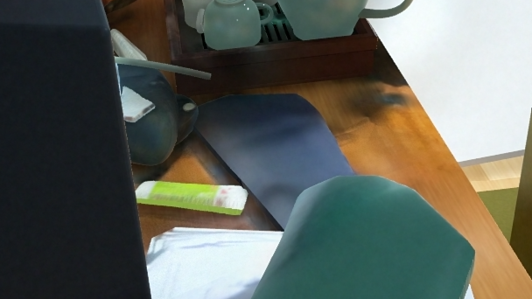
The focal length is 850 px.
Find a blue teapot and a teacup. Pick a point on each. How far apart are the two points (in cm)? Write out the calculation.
Blue teapot: at (333, 6), depth ≈ 87.6 cm
Teacup: at (242, 25), depth ≈ 91.0 cm
Gap across the image ≈ 9.3 cm
Depth gap = 91.0 - 87.6 = 3.4 cm
Total distance = √(gap across the image² + depth gap²) = √(9.3² + 3.4²) = 9.9 cm
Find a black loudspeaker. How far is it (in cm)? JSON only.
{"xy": [23, 192], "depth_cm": 48.1}
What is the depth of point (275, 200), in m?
0.743
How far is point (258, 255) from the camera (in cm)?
69.5
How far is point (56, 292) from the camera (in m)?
0.522
